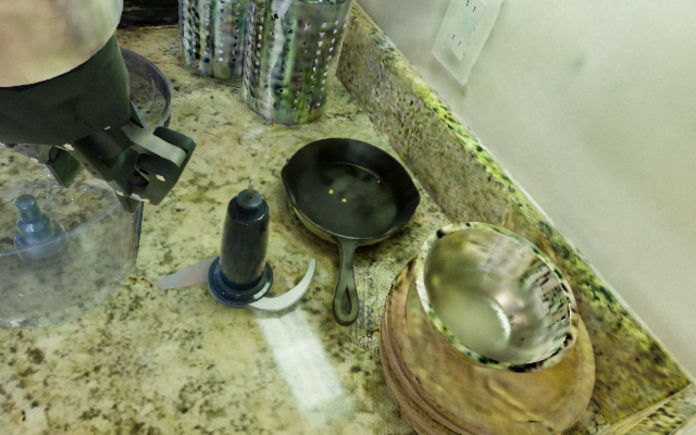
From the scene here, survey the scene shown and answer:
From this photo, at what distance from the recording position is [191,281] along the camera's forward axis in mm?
494

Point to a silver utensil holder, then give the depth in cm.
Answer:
(324, 30), 57.0 cm

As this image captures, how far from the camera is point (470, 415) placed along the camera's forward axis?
0.39m

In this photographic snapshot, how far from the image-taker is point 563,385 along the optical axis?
429mm

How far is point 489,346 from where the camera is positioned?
0.44m

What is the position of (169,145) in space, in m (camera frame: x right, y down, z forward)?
(-0.097, -0.039, 0.274)

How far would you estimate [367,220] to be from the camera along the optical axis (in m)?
0.59

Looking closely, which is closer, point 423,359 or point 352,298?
point 423,359

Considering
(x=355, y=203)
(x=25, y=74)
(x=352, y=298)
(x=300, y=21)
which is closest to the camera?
(x=25, y=74)

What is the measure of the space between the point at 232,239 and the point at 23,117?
8.99 inches

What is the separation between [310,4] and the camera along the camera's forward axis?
1.763ft

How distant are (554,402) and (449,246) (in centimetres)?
15.4

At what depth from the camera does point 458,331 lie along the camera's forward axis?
0.44 meters

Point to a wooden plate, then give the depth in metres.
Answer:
(401,393), 0.432 metres

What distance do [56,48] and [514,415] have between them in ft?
1.29

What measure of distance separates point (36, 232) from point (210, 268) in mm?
153

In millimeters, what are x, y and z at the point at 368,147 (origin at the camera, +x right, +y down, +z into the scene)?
(25, -89, 636)

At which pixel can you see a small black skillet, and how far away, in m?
(336,202), 0.599 m

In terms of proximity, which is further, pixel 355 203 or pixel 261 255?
pixel 355 203

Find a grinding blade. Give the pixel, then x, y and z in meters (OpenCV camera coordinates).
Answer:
(244, 227), at (-0.086, 0.009, 0.414)

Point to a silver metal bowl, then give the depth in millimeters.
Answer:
(473, 270), 469 millimeters

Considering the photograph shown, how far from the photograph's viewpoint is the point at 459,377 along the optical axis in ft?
1.35
